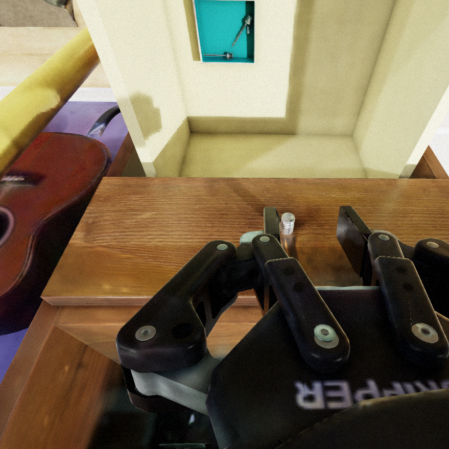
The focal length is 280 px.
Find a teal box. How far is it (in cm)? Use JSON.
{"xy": [229, 9], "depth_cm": 33.4}
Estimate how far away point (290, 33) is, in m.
0.35
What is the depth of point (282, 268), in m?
0.10
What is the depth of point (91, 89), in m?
1.18
